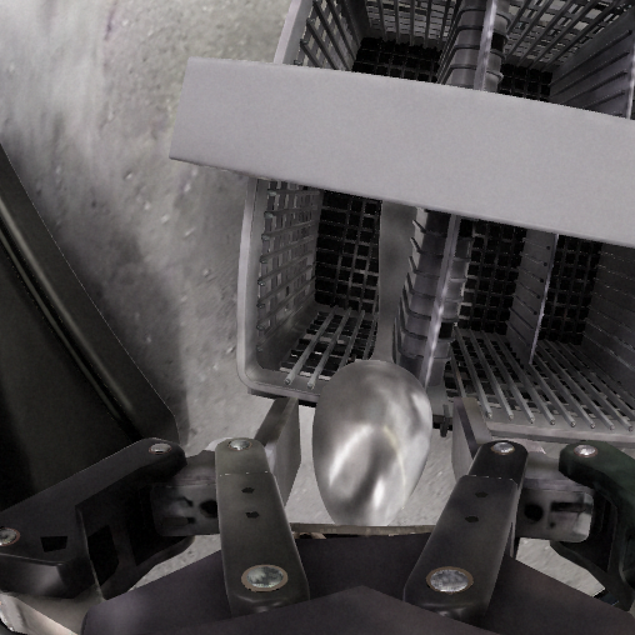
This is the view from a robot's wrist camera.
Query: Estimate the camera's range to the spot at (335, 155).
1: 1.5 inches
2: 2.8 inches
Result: 2
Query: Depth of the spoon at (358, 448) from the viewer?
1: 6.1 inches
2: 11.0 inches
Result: 1
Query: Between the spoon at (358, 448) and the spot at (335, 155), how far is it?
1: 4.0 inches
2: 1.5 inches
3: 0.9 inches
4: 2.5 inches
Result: 1
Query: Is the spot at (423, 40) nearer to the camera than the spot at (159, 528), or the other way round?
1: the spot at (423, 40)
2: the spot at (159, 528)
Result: 2
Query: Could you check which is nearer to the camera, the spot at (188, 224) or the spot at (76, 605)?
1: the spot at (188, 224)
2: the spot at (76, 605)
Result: 2
